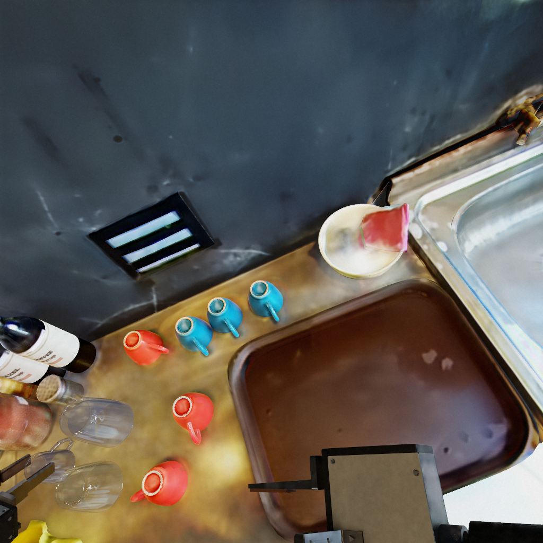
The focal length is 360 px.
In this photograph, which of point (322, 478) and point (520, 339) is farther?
point (520, 339)

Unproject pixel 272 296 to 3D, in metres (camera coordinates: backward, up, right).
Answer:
(-0.652, -0.046, 0.001)

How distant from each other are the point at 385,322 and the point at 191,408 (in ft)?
1.164

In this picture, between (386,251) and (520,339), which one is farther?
(386,251)

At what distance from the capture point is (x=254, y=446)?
1.846ft

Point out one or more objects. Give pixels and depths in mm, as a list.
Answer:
- clear drinking glass (85, 412): 559 mm
- red espresso cup (145, 354): 662 mm

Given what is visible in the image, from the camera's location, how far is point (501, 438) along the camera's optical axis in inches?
20.25

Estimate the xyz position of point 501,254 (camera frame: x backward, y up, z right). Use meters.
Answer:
(-0.760, 0.035, 0.485)

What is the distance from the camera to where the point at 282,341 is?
2.117ft

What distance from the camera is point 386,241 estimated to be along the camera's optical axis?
25.06 inches

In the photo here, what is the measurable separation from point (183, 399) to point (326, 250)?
1.196ft

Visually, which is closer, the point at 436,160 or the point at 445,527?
the point at 445,527

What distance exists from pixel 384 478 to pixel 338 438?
298mm

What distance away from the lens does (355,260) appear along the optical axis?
2.204ft

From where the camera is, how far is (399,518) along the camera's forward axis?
261mm

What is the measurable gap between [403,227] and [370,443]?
1.141ft

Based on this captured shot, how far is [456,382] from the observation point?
560 mm

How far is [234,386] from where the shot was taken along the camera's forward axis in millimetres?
612
